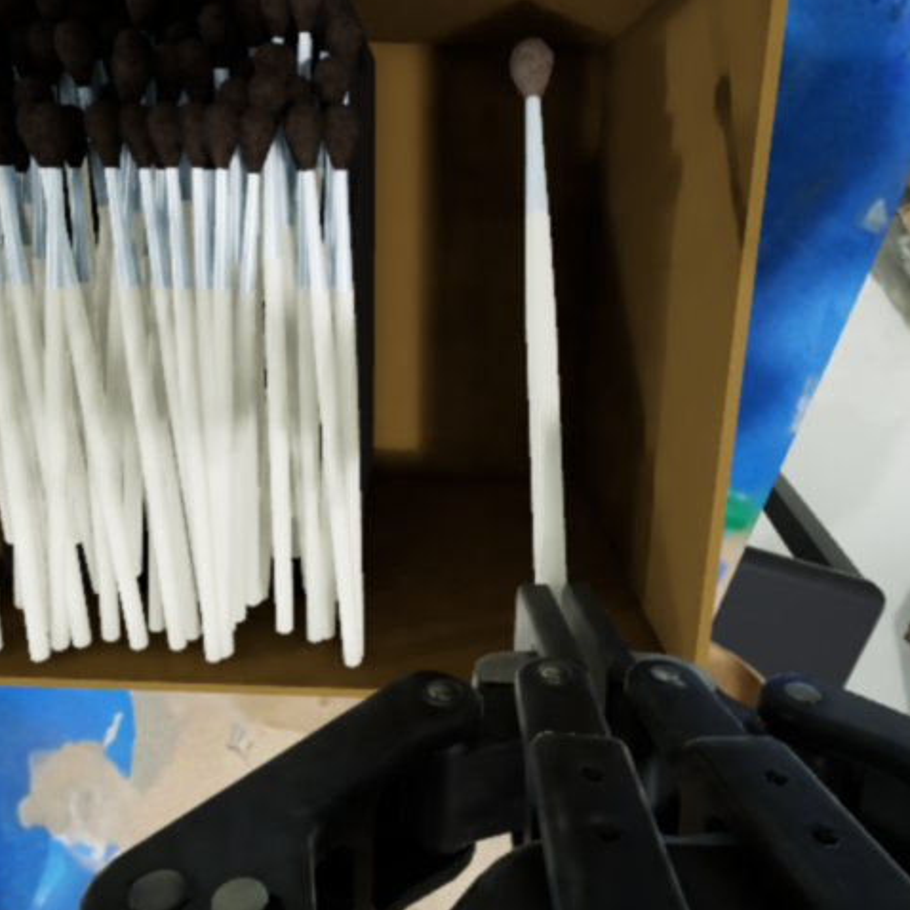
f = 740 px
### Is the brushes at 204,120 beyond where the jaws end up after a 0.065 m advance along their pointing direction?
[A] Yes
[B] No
A

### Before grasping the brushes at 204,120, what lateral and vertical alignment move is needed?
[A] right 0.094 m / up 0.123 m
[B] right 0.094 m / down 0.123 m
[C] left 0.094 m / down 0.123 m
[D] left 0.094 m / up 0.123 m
D

